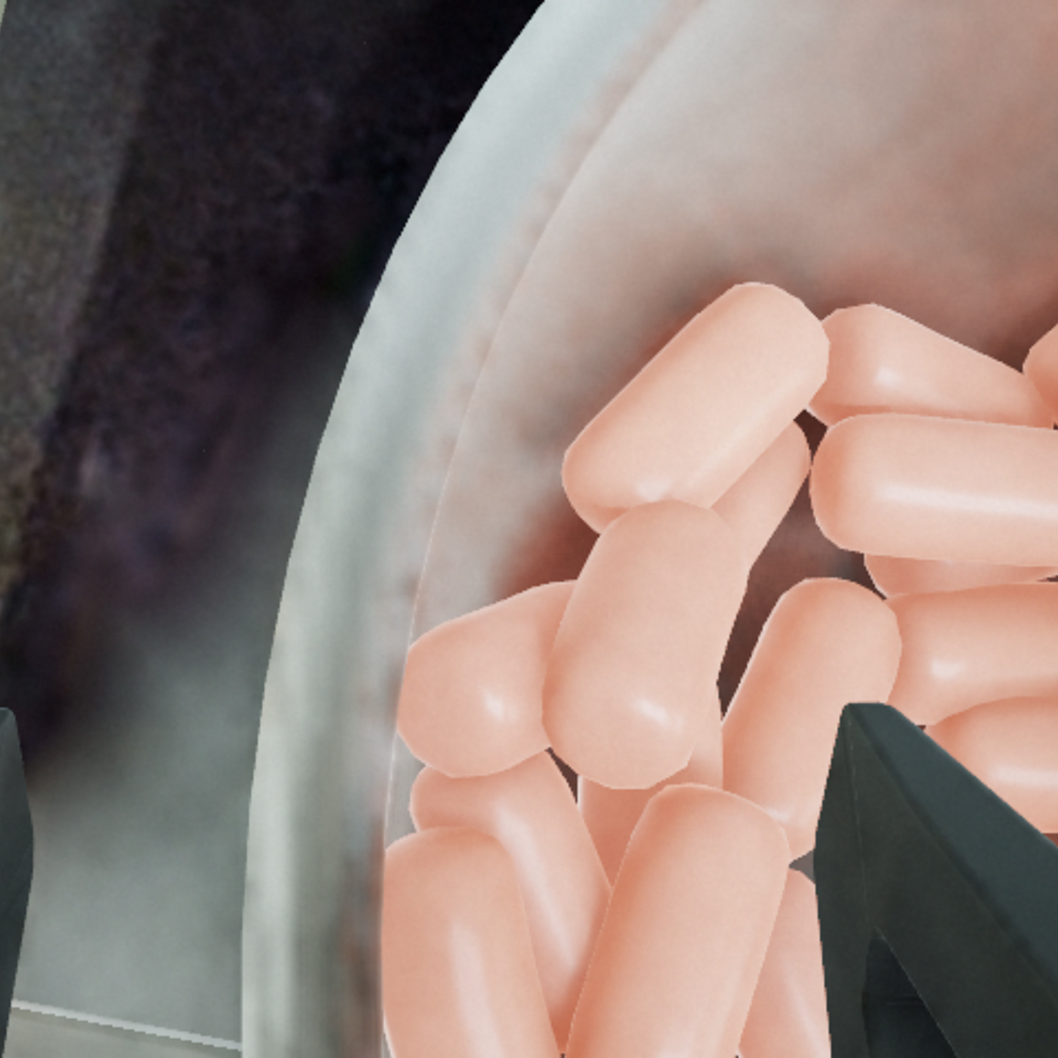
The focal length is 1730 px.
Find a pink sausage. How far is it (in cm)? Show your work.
Location: (693, 397)
Edges: (588, 526), (806, 308)
Apparent span = sqrt((806 - 588)**2 + (526 - 308)**2) = 308 px
Actual span ~ 4.0 cm
Distance = focal length * actual span / apparent span = 1730 * 4.0 / 308 = 22.5 cm
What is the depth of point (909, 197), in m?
0.234
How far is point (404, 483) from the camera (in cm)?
12.4
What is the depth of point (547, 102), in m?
0.135
